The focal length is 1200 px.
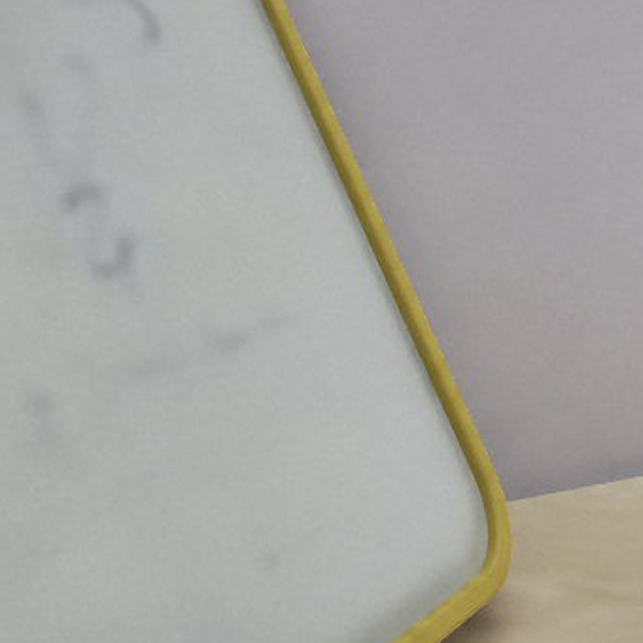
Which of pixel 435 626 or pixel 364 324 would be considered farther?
pixel 364 324

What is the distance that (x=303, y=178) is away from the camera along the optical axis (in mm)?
264

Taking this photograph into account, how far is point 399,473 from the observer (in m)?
0.246

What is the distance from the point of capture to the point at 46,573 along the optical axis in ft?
0.556

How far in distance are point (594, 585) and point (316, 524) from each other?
9.7 cm

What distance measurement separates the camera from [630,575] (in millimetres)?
289

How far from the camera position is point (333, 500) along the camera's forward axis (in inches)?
8.89

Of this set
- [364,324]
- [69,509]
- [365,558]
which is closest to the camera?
[69,509]

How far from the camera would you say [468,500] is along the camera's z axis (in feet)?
0.863

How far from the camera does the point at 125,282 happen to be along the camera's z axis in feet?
0.676

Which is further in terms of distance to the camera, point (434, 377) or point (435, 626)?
point (434, 377)

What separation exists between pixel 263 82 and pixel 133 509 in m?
0.116

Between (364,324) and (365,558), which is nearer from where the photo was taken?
(365,558)

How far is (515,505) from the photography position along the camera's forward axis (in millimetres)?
342

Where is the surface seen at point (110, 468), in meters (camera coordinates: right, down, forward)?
(-0.032, 0.022, 0.186)

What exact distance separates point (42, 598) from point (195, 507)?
3.5cm

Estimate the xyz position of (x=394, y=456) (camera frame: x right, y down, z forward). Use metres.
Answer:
(0.015, 0.028, 0.247)

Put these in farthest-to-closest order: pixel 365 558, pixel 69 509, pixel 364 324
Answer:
pixel 364 324
pixel 365 558
pixel 69 509

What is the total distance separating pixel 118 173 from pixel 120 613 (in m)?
0.079

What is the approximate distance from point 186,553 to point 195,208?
0.069 metres

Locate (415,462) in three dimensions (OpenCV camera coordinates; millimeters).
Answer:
(20, 30, 253)

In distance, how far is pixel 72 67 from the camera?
218 mm

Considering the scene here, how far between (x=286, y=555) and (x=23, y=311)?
62 mm
